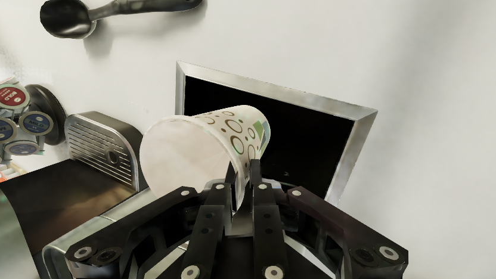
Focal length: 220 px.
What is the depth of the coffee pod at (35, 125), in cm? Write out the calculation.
Real size ≈ 4.9 cm
Endpoints: (34, 135), (37, 111)
Size in pixels = √((37 - 34)² + (135 - 111)²) = 24 px
Depth = focal length · real size / size in pixels = 220 · 4.9 / 24 = 44.9 cm
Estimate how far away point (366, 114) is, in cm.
26.0
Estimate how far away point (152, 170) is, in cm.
18.3
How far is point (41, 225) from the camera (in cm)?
32.8
